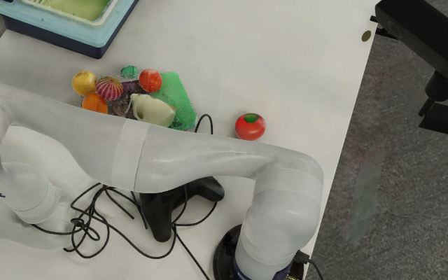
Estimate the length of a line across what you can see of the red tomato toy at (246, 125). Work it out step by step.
Physical size ≈ 6.0 cm
Edges: (235, 124), (265, 129)
Size in pixels = √((265 − 235)² + (129 − 124)²) = 30 px
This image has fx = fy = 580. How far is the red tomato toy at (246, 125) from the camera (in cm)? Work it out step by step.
Distance = focal length × physical size ÷ size in pixels = 580 × 6.0 ÷ 30 = 116.0 cm
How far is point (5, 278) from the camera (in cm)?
99.0
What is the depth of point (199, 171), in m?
0.75
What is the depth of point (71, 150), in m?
0.73
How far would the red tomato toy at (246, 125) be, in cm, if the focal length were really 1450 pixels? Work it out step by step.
Distance = focal length × physical size ÷ size in pixels = 1450 × 6.0 ÷ 30 = 290.0 cm
